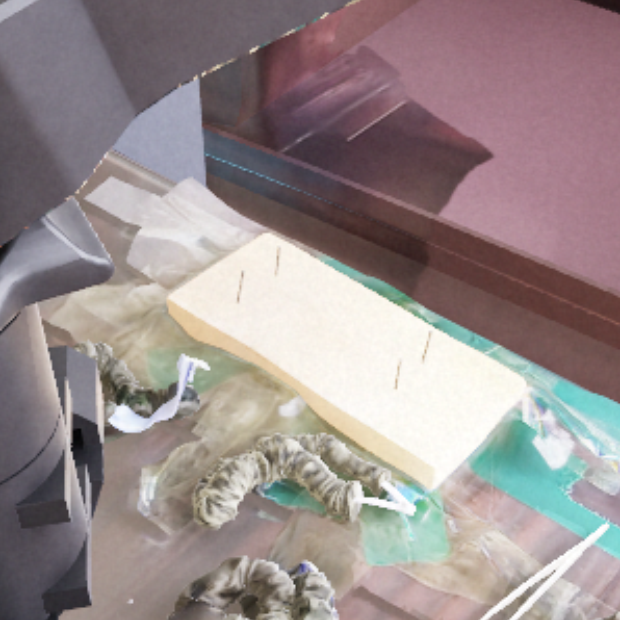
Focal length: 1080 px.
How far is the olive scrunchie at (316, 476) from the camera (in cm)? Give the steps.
Real size ≈ 9.1 cm
Edge pixels: (198, 482), (390, 473)
Size in pixels = √((390 - 198)² + (482 - 473)²) = 192 px
Depth = focal length × real size / size in pixels = 1080 × 9.1 / 192 = 51.2 cm
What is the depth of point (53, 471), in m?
0.299
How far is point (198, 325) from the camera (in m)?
0.580
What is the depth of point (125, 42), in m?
0.236
